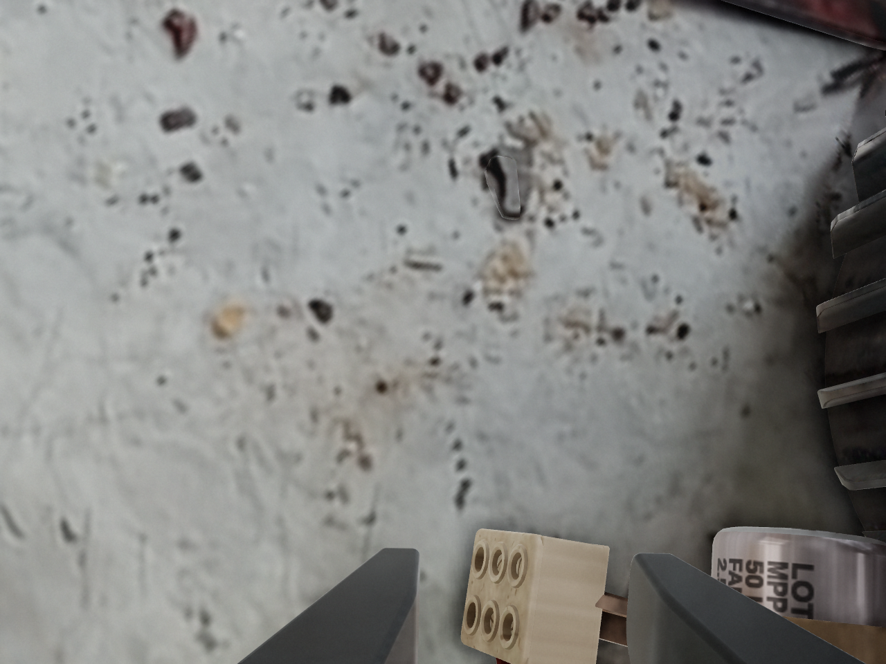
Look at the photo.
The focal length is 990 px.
### how far to pixel 876,140 from gripper tips in each direction
A. left by 69 mm / up by 44 mm / forward by 84 mm
B. right by 69 mm / down by 44 mm / forward by 84 mm
C. right by 69 mm / up by 44 mm / forward by 84 mm
D. left by 69 mm / down by 44 mm / forward by 84 mm
C

### Please estimate the fingertips' distance from pixel 691,116.
A. 122 mm
B. 207 mm
A

### Work out where to send the fingers, relative to themselves, to reach pixel 786,245.
A. left by 59 mm / up by 23 mm / forward by 97 mm
B. right by 59 mm / up by 23 mm / forward by 97 mm
C. left by 59 mm / down by 23 mm / forward by 97 mm
D. right by 59 mm / down by 23 mm / forward by 97 mm
B

